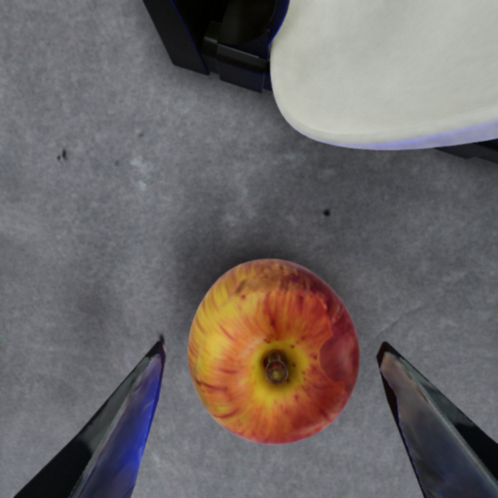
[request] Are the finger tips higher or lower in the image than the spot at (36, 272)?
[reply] lower
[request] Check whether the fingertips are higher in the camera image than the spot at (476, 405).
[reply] yep
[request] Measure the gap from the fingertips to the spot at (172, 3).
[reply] around 5.2 in
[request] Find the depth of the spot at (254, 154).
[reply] around 5.8 in
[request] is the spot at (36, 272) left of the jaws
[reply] yep
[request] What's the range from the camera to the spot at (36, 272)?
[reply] around 6.2 in
